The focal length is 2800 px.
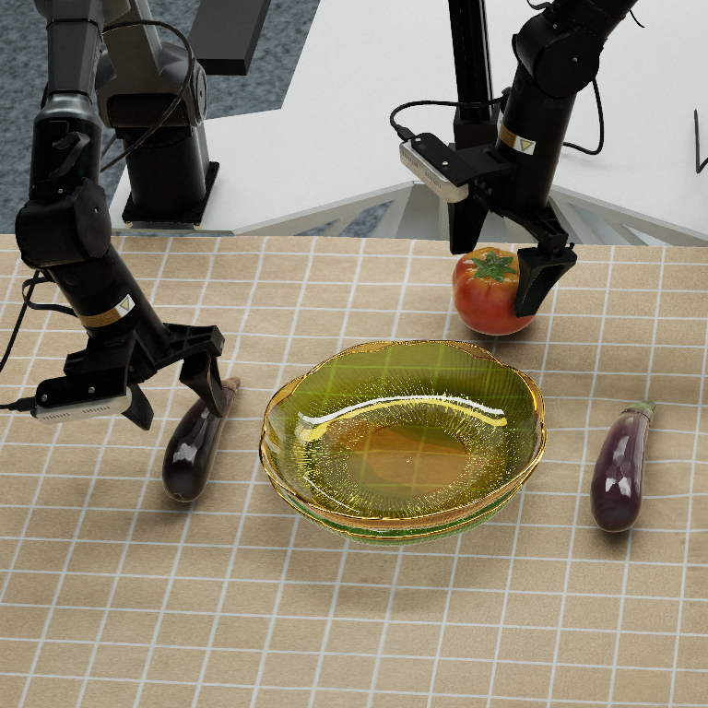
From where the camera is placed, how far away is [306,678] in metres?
2.262

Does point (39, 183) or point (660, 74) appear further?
point (660, 74)

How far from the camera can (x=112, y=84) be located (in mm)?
2614

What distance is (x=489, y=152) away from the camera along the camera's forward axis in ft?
8.106

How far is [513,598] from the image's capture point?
7.560ft

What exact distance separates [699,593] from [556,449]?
0.212 metres

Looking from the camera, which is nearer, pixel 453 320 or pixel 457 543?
pixel 457 543

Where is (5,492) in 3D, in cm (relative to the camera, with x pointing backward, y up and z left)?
(-246.6, -12.2, 30.7)

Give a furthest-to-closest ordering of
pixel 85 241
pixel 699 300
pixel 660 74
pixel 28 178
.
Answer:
pixel 28 178 > pixel 660 74 > pixel 699 300 > pixel 85 241

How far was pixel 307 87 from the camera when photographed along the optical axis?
9.457ft

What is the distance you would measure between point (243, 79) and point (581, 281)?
5.520 ft

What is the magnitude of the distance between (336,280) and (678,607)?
53.4cm

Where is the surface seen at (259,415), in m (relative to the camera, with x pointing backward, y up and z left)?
(-2.501, -0.055, 0.084)

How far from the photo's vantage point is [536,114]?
2433 mm

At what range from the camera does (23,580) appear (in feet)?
7.814

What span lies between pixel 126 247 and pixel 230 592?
48.8cm

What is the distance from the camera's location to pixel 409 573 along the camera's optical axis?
2339mm
